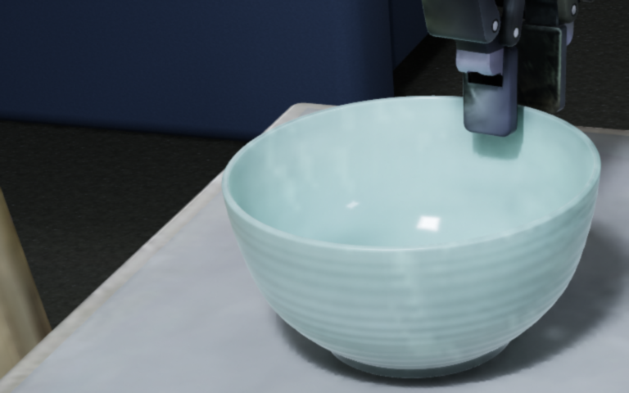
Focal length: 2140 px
[INFO] the green bowl at (338, 207) ↔ pixel (518, 64) distance: 0.100 m
[INFO] range to pixel (427, 103): 0.912 m
[INFO] range to the green bowl at (338, 207): 0.913 m
[INFO] pixel (427, 103)–pixel (495, 336) distance: 0.134 m
